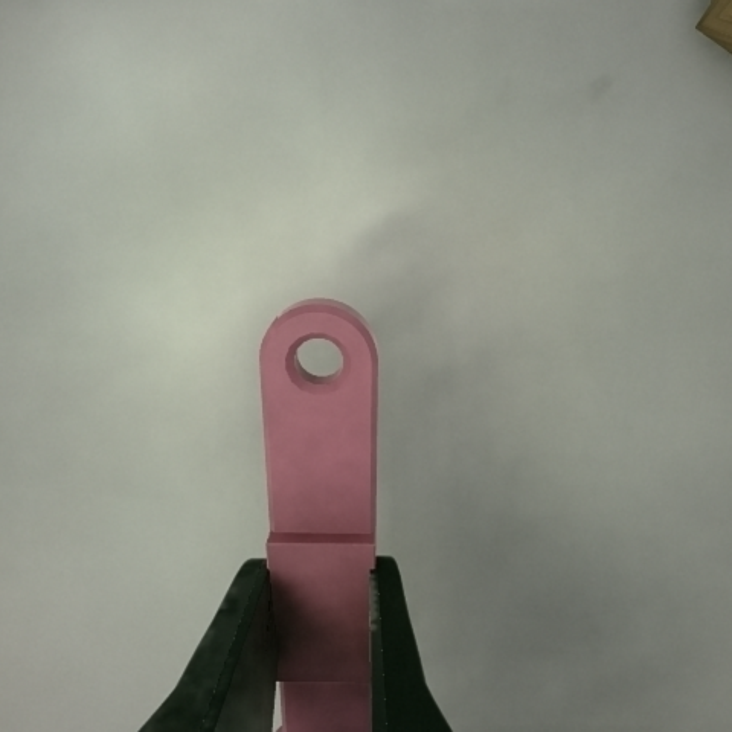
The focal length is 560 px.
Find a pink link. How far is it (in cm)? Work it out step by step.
Location: (336, 664)
Edge pixels: (268, 514), (376, 514)
Span in the image = 376 - 268 = 108 px
Actual span ≈ 1.8 cm
Distance = focal length * actual span / span in the image = 560 * 1.8 / 108 = 9.3 cm
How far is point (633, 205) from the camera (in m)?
0.124
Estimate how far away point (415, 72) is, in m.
0.115
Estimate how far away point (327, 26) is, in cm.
11.3
